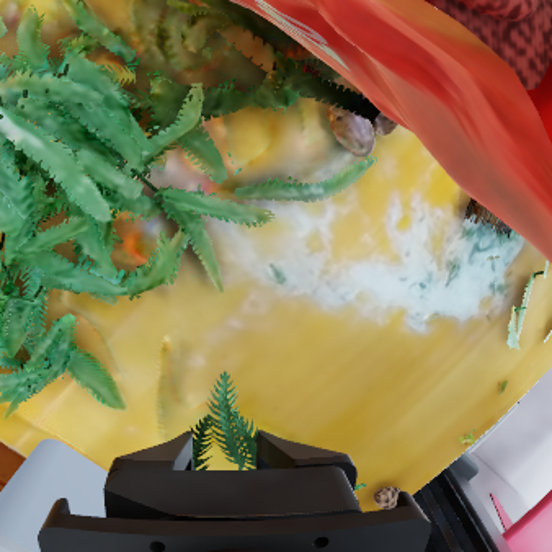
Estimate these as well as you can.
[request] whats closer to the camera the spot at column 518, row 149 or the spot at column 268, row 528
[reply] the spot at column 518, row 149
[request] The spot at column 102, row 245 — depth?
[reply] 21.4 cm
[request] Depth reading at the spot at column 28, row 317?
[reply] 23.3 cm
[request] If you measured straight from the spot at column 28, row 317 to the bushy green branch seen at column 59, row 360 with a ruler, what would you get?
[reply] 3.3 cm
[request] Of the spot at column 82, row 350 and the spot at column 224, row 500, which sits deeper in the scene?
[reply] the spot at column 82, row 350
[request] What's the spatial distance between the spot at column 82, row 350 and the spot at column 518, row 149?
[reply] 26.1 cm
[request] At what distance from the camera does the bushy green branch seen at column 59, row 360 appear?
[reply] 24.4 cm
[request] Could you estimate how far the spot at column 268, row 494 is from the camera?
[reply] 11.1 cm
